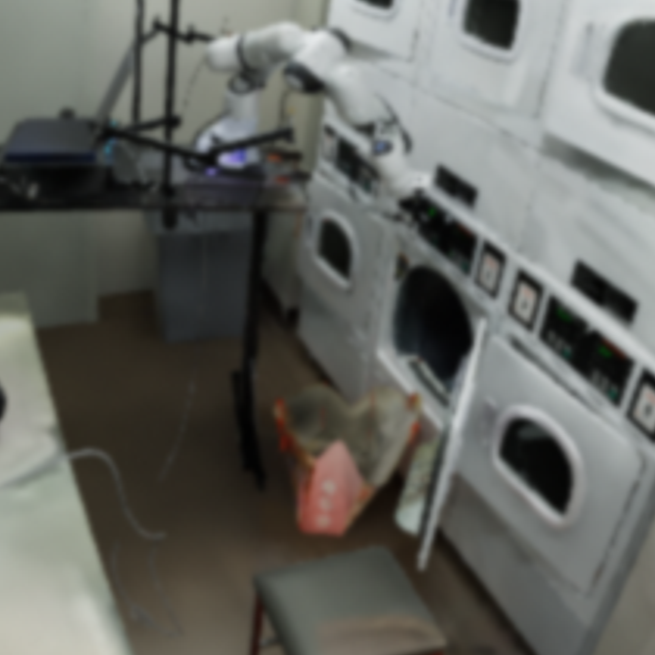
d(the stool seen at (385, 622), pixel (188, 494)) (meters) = 1.25
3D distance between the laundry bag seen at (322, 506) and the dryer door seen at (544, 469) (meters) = 0.89
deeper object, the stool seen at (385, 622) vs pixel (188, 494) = pixel (188, 494)
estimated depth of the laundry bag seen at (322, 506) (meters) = 2.66
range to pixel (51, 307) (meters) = 3.66
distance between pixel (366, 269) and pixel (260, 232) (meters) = 0.47
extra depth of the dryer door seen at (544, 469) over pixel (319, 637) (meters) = 0.38
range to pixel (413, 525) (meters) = 2.00
